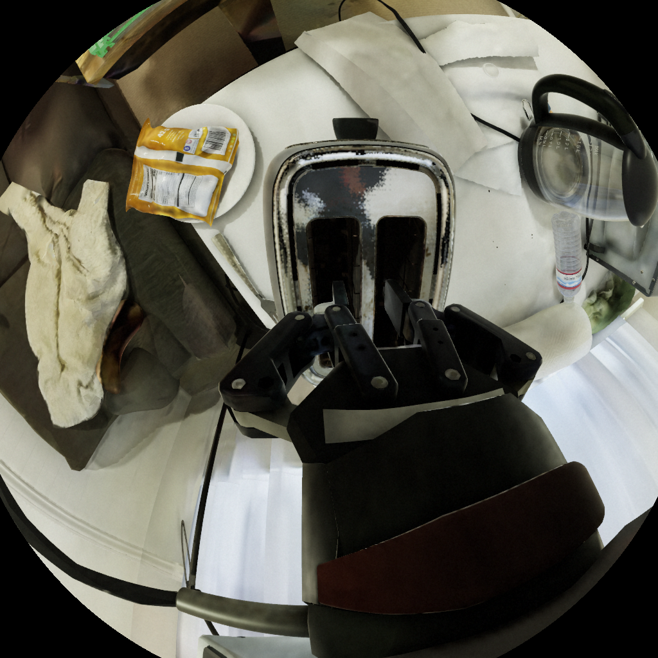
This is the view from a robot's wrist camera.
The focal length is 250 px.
camera range to the silver fork near (x=269, y=308) (cm) = 40.4
the glass electric kettle near (x=563, y=177) or the clear plastic bottle near (x=571, y=241) in front = glass electric kettle
the spot at (x=250, y=252) behind the orange snack bag near (x=186, y=187) (depth) (cm) = 9.8
estimated depth of the white paper sheet near (x=429, y=96) (cm) = 20.7
